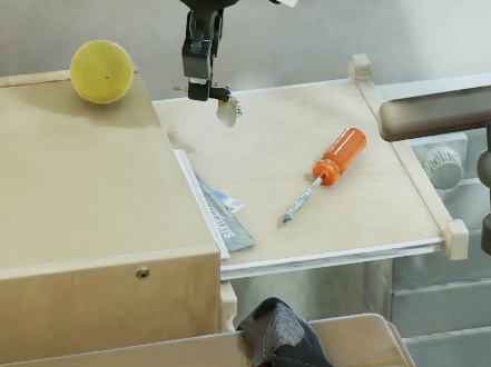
**Question:** In the real world, how wide is the yellow lemon?
**Answer:** 0.07 meters.

**Question:** Estimate how far from the lens the orange screwdriver is.
**Answer:** 3.33 meters.

